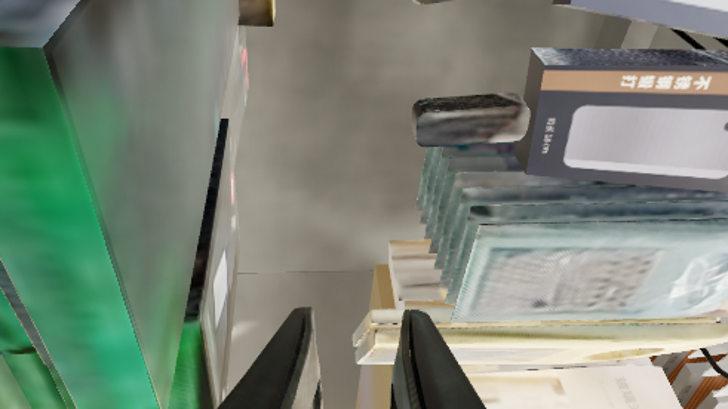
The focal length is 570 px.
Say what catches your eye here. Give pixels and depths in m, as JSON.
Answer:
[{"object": "hanging teal packets", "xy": [639, 249], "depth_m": 0.397}, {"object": "flat hanging package", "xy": [562, 347], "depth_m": 0.486}]

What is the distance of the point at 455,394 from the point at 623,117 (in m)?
0.332

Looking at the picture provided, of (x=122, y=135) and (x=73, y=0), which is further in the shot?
(x=122, y=135)

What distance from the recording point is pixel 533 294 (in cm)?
41.8

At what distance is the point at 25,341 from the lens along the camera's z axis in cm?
18.1

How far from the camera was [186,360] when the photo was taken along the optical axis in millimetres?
210

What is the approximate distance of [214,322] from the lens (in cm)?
23.2

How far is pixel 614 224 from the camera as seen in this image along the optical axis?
1.258 ft

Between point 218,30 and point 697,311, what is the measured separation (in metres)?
0.414

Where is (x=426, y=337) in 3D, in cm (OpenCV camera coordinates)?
(1.0, 2.0, 8.8)

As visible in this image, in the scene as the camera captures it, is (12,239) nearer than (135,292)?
Yes

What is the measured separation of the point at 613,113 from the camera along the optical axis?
1.164ft

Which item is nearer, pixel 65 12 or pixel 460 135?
pixel 65 12

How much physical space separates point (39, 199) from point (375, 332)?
1.219ft

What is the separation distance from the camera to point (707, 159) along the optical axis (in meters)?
0.385

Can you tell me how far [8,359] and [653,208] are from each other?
0.393 metres

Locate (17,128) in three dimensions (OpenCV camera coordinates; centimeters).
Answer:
(-5.6, -1.2, 9.1)

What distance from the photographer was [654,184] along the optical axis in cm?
39.4
